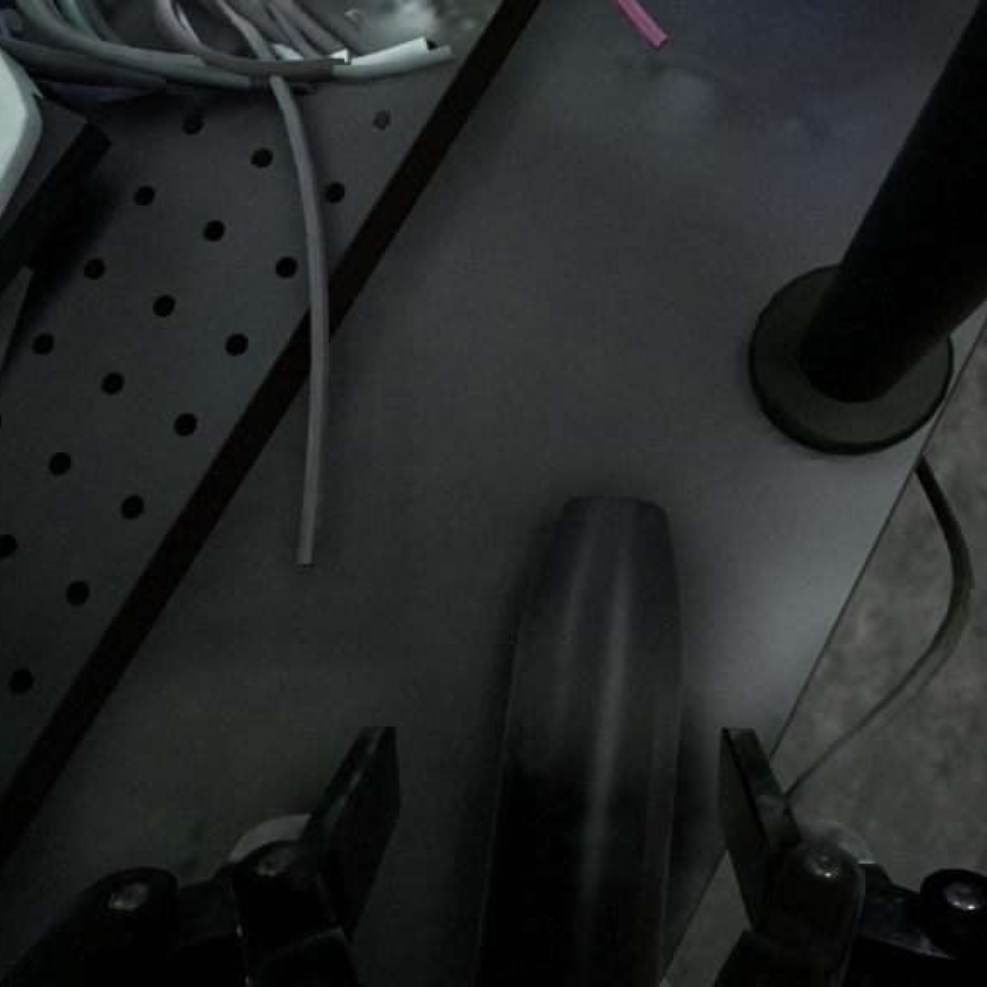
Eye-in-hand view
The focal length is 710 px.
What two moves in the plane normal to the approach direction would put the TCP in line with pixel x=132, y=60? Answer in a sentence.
The lateral and vertical move bringing the gripper in line with pixel x=132, y=60 is 0.112 metres to the left and 0.163 metres up.
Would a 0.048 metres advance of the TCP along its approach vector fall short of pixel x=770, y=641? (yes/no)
no
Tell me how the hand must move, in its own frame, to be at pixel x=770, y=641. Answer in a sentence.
The hand-frame displacement from the fingertips to pixel x=770, y=641 is 0.054 metres to the right, 0.016 metres up and 0.022 metres forward.
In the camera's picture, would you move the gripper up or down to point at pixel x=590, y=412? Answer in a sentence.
In the wrist camera frame, the gripper points at pixel x=590, y=412 by going up.
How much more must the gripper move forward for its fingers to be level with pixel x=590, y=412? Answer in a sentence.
Moving straight along its axis, the tool tip reaches the level of pixel x=590, y=412 after 0.051 metres.
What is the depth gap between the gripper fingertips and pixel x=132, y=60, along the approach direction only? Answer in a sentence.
Measured along the approach axis, the fingertips are short of pixel x=132, y=60 by 0.062 metres.
